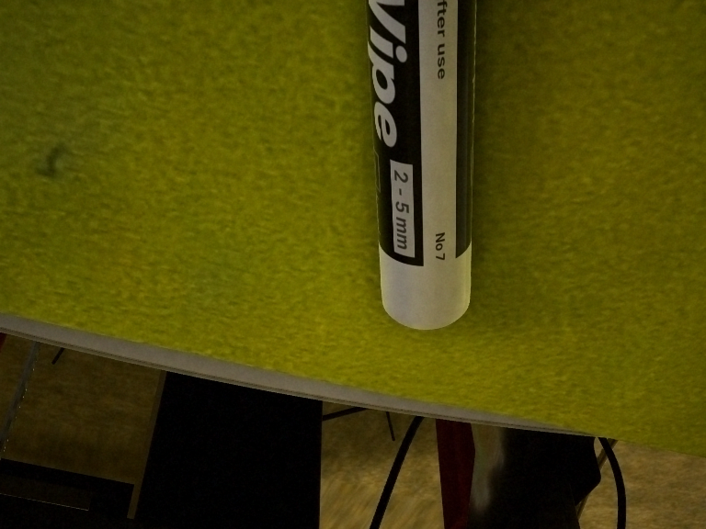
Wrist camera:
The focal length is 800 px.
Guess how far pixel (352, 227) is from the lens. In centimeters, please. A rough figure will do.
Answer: ~16cm
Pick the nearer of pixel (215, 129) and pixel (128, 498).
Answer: pixel (215, 129)
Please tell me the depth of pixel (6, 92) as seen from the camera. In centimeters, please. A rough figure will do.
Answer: ~15cm
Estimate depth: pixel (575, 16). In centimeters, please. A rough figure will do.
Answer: ~14cm
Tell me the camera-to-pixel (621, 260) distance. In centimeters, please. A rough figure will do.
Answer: ~17cm
